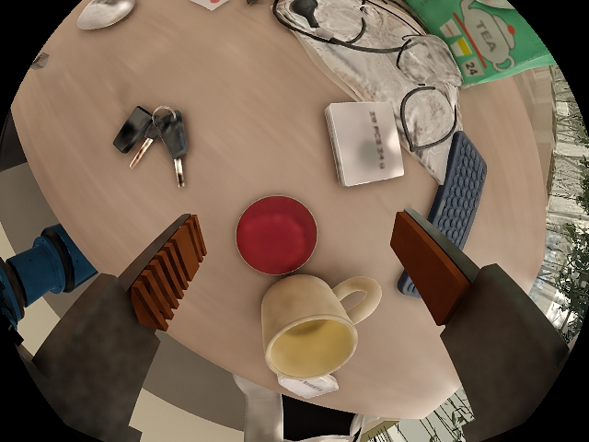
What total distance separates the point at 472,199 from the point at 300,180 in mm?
300

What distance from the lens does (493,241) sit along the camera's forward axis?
319 millimetres

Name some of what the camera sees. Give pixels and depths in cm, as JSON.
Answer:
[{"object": "small white square box", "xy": [354, 128], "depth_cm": 20.5}, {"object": "blue keyboard", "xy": [455, 191], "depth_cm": 25.1}, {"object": "cream mug", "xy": [296, 348], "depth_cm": 22.5}, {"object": "red round coaster", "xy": [269, 219], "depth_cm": 22.3}]

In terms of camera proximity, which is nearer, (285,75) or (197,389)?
(285,75)

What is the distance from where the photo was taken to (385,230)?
0.255m

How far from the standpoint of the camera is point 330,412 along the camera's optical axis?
17.11 inches

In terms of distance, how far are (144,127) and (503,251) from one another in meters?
0.732

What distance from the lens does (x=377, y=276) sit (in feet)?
0.877

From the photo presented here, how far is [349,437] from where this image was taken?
0.349 metres

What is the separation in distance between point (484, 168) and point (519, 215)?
290 mm

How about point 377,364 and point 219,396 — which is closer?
point 377,364

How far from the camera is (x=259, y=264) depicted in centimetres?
23.1

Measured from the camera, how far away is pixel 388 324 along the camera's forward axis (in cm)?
29.3

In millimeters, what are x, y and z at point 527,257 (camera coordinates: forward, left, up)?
(402, -817, -127)

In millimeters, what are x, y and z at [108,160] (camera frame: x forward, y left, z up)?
(178, 226, 73)

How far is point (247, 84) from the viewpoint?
0.634 ft

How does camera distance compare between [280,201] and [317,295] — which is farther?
[280,201]

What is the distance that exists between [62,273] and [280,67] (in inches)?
21.43
